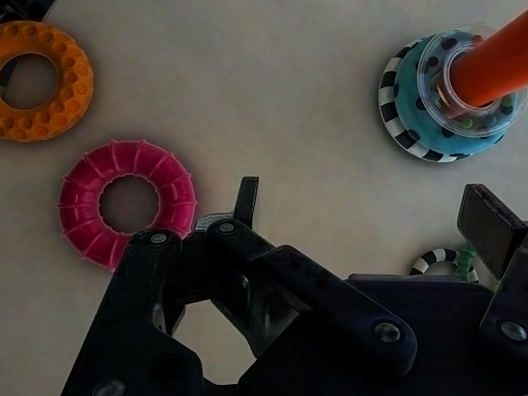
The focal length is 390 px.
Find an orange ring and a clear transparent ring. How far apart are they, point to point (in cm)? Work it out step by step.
Orange ring: pixel (65, 62), depth: about 28.2 cm
Clear transparent ring: pixel (475, 118), depth: about 26.5 cm
Offset in the image plane: about 29.0 cm
Depth offset = 28.2 - 26.5 = 1.7 cm
Total distance = sqrt(offset in the image plane^2 + depth offset^2) = sqrt(29.0^2 + 1.7^2) = 29.0 cm
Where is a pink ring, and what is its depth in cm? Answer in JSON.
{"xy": [175, 208], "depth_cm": 27.8}
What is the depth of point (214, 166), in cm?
31.1
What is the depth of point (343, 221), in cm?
32.2
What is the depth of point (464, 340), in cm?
8.4
